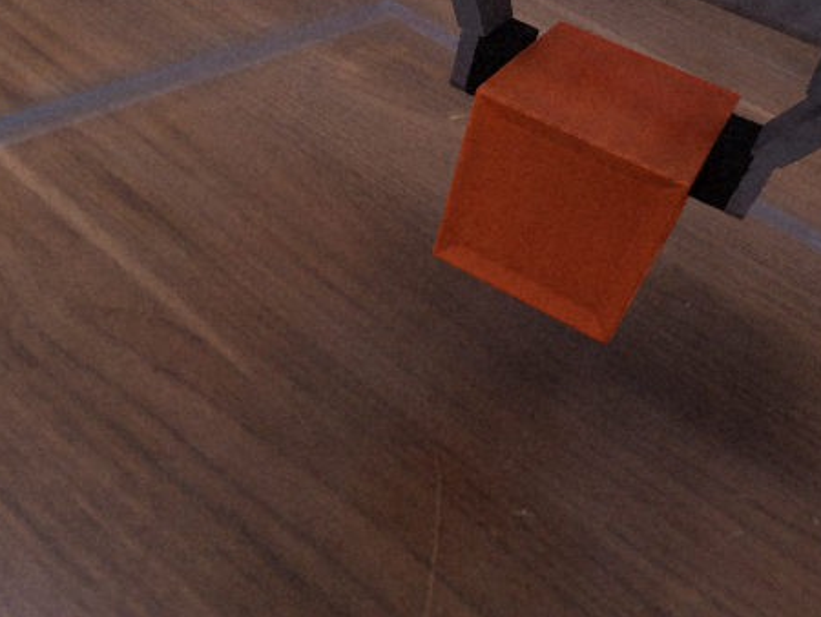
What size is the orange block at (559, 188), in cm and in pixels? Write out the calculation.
Real size ≈ 7.3 cm
Edge pixels: (505, 293), (632, 49)
Size in the image = √((632 - 505)² + (293 - 49)²) = 275 px
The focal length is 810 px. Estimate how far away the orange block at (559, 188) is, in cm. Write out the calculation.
Distance = focal length · real size / size in the image = 810 · 7.3 / 275 = 21.5 cm
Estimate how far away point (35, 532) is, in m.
0.20
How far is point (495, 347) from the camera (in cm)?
28.3
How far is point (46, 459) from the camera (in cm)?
22.0
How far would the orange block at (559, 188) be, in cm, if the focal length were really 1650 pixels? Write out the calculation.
Distance = focal length · real size / size in the image = 1650 · 7.3 / 275 = 43.8 cm
